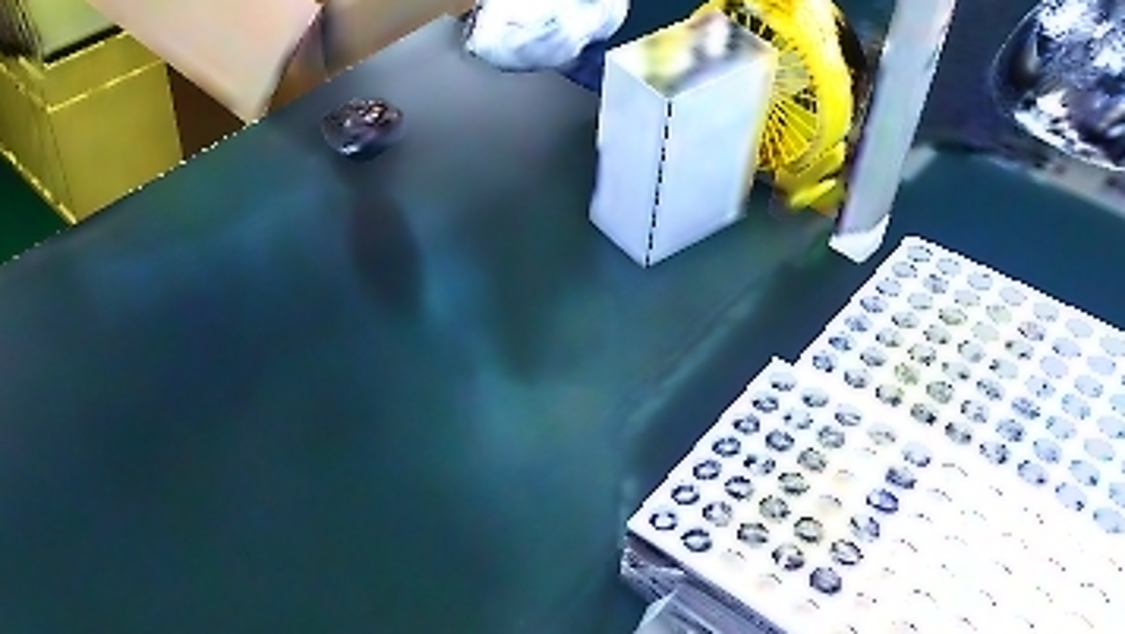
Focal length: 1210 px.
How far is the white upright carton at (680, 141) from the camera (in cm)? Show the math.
True size: about 29.8 cm
Endpoints: (666, 258), (697, 16)
Apparent size = sqrt((697 - 666)^2 + (258 - 16)^2) = 244 px
Depth = focal length * true size / apparent size = 1210 * 29.8 / 244 = 147.8 cm
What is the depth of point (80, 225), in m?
1.525
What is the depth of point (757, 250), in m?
1.504
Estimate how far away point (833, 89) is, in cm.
142.3
